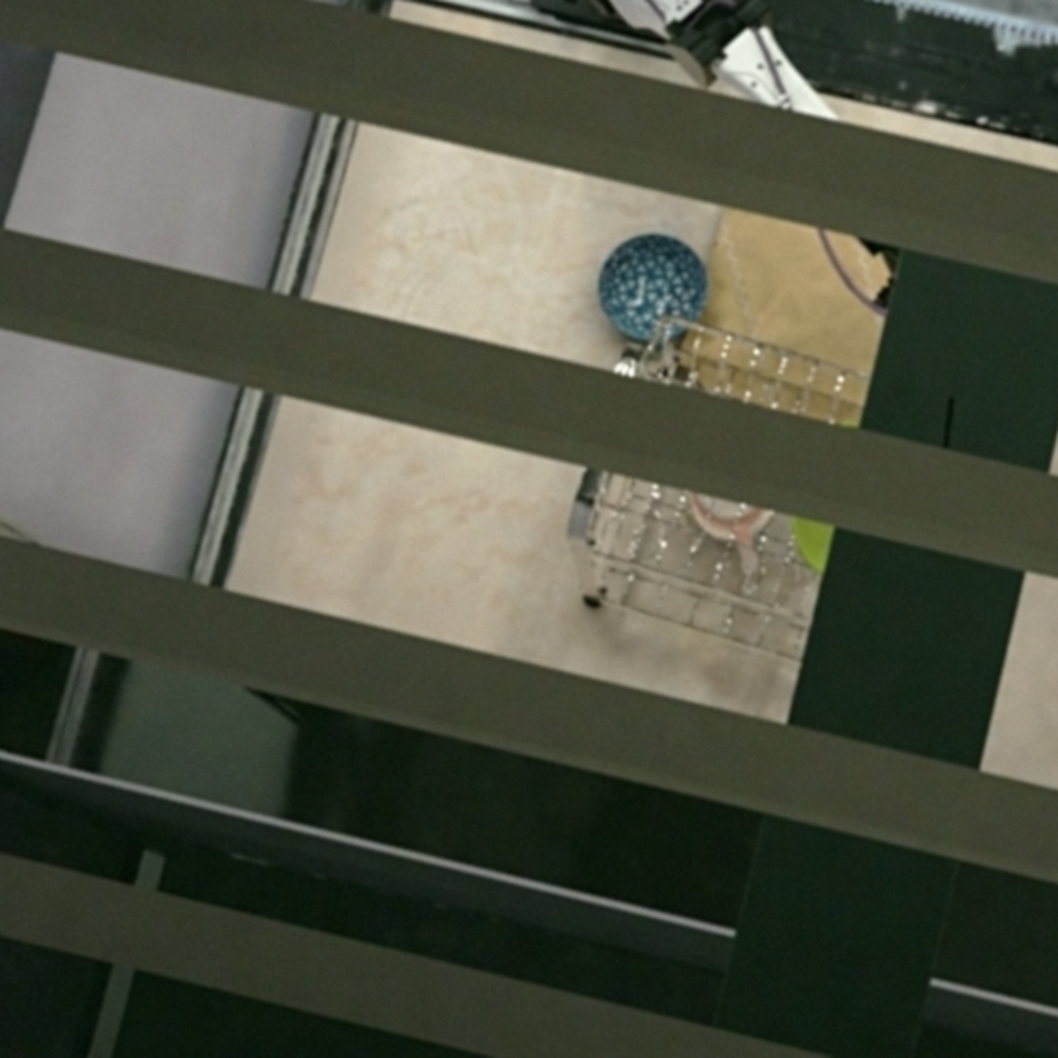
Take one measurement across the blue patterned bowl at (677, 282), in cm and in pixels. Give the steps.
Real span: about 11.8 cm
Edges: (601, 306), (702, 261)
Span in pixels = sqrt((702 - 601)^2 + (306 - 261)^2) = 111 px
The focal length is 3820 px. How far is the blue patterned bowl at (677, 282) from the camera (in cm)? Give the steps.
Depth = focal length * real span / span in pixels = 3820 * 11.8 / 111 = 406.1 cm
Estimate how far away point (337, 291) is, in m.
4.150
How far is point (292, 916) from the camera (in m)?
4.029
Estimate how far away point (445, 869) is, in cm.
317.9
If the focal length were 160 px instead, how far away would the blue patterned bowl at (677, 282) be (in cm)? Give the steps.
Depth = focal length * real span / span in pixels = 160 * 11.8 / 111 = 17.0 cm
